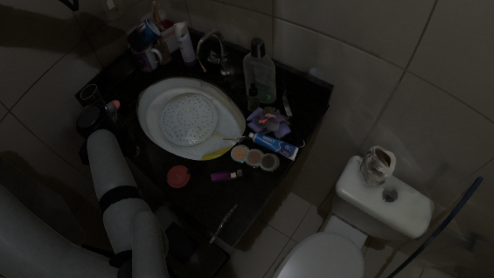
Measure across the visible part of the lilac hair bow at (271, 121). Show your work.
Physical span ≈ 11.3 cm
Opposite edges: (249, 115), (289, 127)
Span in pixels = √((289 − 249)² + (127 − 115)²) = 42 px
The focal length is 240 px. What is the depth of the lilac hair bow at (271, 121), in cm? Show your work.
Distance from the camera = focal length × physical span ÷ span in pixels = 240 × 11.3 ÷ 42 = 64.6 cm
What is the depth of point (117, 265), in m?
0.171
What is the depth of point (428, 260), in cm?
100.5
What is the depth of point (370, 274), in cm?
109.3
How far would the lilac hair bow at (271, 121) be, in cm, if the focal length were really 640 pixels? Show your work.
Distance from the camera = focal length × physical span ÷ span in pixels = 640 × 11.3 ÷ 42 = 172.2 cm
